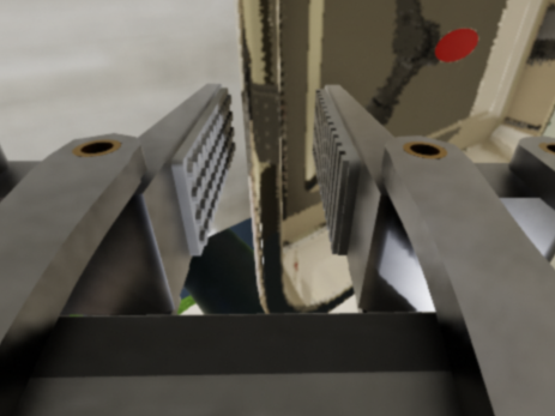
depth at the point at (511, 26) - 20.7cm
the point at (160, 44) range from camera - 14.4cm
Euclidean the point at (434, 6)–the point at (218, 79) - 11.1cm
camera-to-point at (342, 240) distance - 6.3cm
the point at (248, 296) observed depth - 52.6cm
lens-to-point at (13, 91) distance - 11.8cm
the point at (434, 6) distance to camera - 14.9cm
